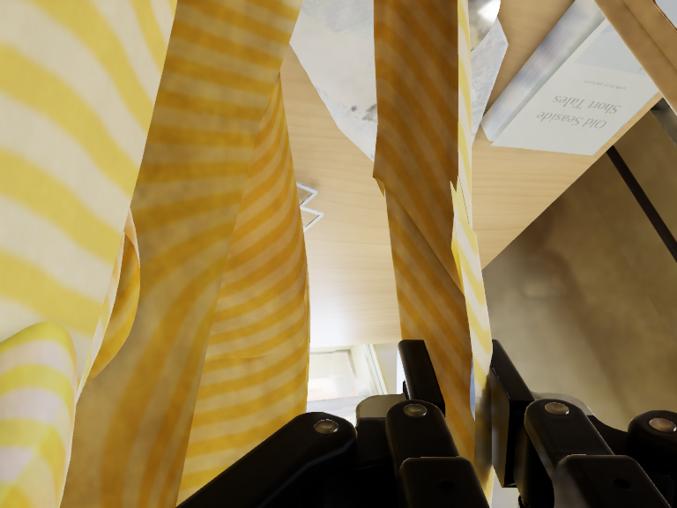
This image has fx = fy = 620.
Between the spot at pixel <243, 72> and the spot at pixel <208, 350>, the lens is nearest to the spot at pixel <243, 72>.
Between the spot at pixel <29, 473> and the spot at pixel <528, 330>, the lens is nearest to the spot at pixel <29, 473>.
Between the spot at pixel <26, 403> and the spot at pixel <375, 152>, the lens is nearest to the spot at pixel <26, 403>.
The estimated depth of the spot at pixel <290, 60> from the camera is 423 mm.
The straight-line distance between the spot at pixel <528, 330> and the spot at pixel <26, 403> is 1132 mm.
